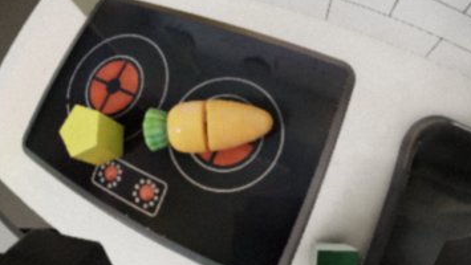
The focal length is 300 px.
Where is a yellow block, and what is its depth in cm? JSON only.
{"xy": [80, 134], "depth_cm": 18.8}
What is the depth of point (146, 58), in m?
0.25
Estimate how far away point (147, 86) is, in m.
0.24
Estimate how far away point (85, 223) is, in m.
0.21
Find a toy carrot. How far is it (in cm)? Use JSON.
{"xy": [240, 117], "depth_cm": 19.9}
